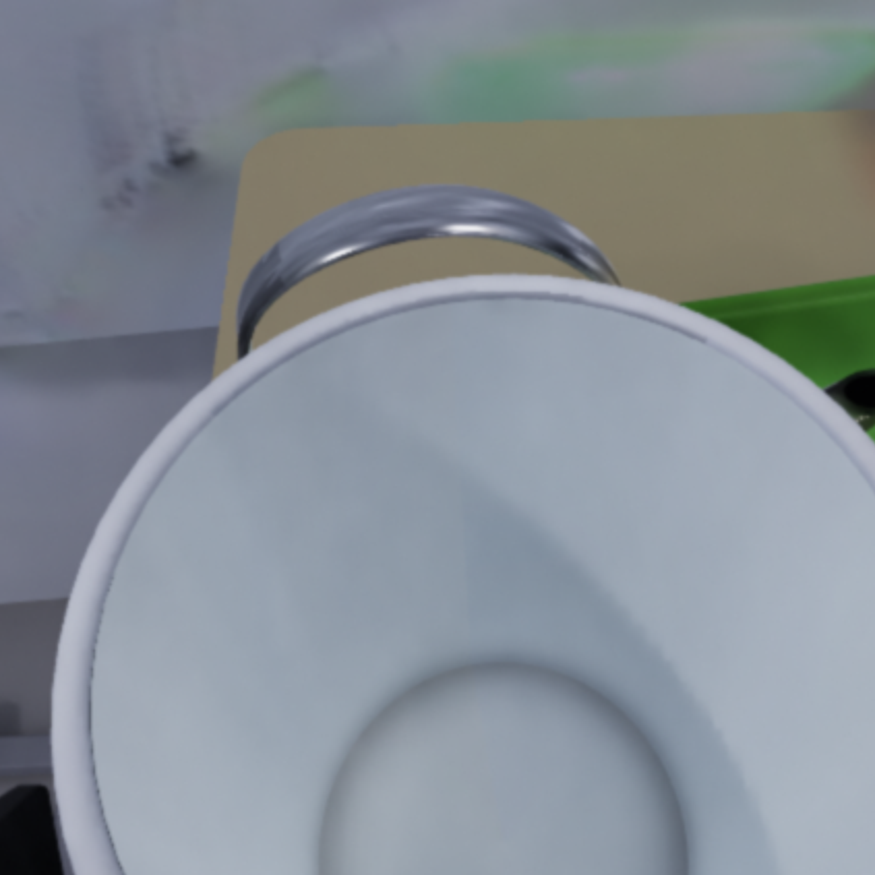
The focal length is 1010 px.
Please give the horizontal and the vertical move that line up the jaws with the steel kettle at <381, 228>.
Left by 1.8 cm / up by 4.0 cm
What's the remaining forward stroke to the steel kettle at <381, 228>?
10.1 cm
